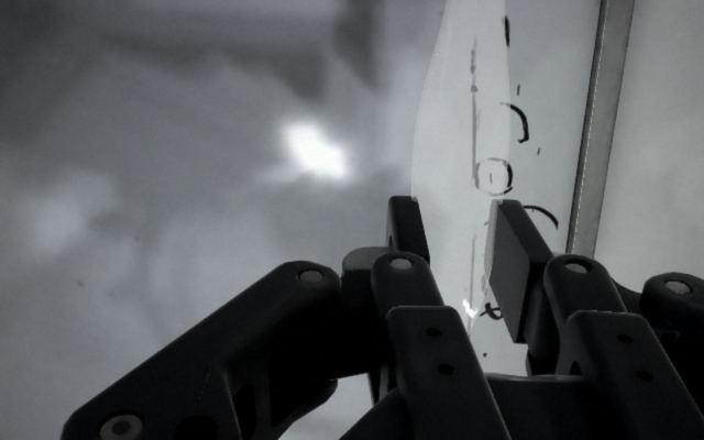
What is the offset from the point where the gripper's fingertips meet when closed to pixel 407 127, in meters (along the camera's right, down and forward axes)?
(-0.006, -0.037, 0.067)

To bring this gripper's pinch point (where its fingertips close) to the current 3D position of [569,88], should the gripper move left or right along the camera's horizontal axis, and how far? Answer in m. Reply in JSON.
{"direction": "right", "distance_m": 0.059}

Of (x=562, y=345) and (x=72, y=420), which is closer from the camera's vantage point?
(x=72, y=420)

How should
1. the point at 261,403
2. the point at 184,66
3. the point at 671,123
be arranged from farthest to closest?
1. the point at 671,123
2. the point at 184,66
3. the point at 261,403

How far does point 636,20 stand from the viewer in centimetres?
25.5

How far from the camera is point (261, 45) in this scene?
215mm

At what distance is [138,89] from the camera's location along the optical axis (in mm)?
213

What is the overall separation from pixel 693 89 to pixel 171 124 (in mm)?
220

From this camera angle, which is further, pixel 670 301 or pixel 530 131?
pixel 530 131

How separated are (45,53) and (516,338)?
6.61 inches

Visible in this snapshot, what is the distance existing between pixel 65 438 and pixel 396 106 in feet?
0.582

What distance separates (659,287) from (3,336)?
227 millimetres

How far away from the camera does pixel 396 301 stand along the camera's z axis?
11.3 centimetres

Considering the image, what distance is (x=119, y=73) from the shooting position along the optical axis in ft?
0.686

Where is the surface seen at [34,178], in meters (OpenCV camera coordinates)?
(-0.109, -0.014, 0.218)

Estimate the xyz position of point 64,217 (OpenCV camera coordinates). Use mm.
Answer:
(-103, -1, 226)

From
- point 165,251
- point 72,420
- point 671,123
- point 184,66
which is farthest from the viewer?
point 671,123

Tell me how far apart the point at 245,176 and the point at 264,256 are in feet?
0.115

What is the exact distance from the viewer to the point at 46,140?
21.3 centimetres

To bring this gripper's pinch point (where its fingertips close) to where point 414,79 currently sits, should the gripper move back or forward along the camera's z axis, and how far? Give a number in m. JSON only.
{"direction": "forward", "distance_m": 0.060}

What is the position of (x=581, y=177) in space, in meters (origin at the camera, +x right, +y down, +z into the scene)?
(0.096, -0.018, 0.264)

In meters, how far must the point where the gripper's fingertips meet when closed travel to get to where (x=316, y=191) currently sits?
0.082

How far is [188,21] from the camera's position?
20.7cm

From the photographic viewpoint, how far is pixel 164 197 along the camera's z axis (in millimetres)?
231

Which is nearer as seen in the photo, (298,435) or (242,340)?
(242,340)

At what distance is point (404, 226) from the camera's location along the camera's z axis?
150 millimetres

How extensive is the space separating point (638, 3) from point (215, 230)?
190mm
